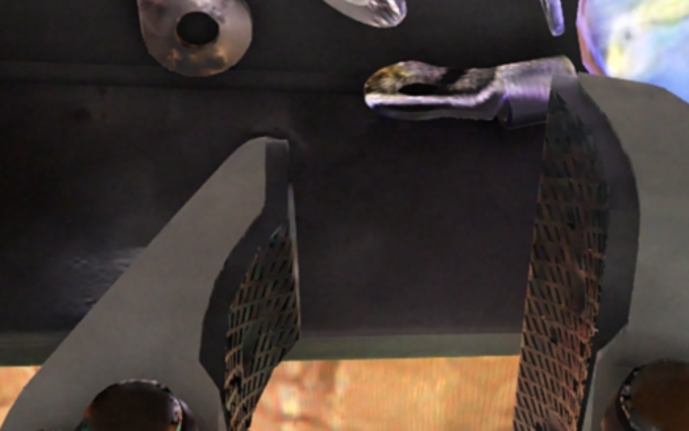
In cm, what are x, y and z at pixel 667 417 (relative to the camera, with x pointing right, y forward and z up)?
(2.4, 7.9, -1.5)

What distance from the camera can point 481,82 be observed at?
21.7cm

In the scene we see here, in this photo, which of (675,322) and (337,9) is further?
(337,9)

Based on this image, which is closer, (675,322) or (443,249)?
(675,322)

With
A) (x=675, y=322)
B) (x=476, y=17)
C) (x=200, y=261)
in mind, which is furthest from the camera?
(x=476, y=17)

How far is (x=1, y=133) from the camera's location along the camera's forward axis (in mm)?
216

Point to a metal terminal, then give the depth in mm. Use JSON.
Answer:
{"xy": [160, 44], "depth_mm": 218}

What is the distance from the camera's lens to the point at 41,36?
220 mm

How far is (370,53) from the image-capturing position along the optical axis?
227 mm

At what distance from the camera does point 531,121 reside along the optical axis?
0.222m

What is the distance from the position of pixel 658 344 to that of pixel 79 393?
5.2cm

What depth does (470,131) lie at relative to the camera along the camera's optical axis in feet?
0.746

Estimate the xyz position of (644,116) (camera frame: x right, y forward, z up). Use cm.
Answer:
(2.7, 9.6, 0.9)

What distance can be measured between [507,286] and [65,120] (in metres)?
0.094

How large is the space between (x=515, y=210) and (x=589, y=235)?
0.386 feet

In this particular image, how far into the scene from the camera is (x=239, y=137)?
8.72 inches

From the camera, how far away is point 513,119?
0.719ft
